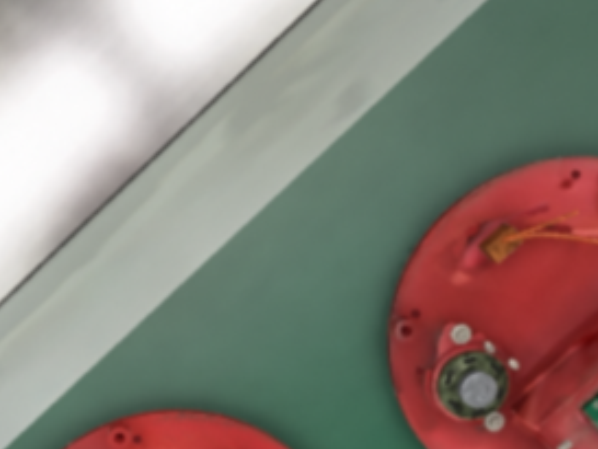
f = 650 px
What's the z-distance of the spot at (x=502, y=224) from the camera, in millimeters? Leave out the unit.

246

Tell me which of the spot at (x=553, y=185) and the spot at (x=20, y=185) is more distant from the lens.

spot at (x=553, y=185)

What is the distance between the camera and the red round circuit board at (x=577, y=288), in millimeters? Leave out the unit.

259

